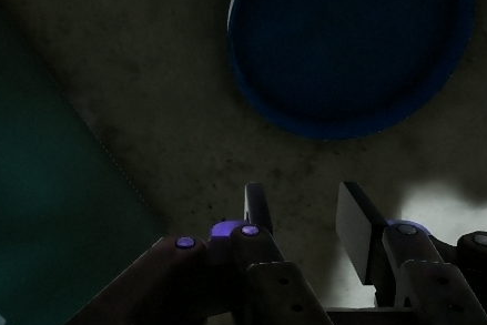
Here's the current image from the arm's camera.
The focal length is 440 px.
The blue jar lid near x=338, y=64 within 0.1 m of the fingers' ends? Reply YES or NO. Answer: YES
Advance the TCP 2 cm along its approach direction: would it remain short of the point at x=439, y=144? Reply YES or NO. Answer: YES
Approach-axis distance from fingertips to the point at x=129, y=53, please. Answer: About 4.4 cm
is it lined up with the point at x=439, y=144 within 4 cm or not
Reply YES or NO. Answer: NO
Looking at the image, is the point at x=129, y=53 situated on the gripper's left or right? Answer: Left
